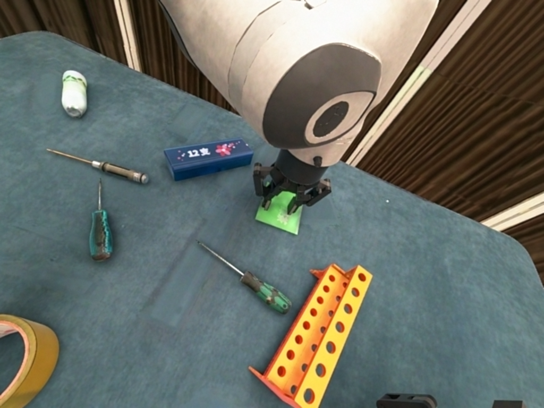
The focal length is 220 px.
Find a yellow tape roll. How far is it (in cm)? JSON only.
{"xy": [42, 339], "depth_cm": 24.1}
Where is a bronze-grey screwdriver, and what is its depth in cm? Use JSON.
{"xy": [137, 178], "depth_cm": 39.8}
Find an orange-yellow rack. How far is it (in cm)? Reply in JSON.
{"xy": [325, 294], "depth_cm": 32.4}
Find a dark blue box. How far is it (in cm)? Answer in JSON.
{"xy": [234, 152], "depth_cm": 45.5}
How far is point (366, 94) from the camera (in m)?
0.170
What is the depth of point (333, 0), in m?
0.148
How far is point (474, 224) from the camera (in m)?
0.585
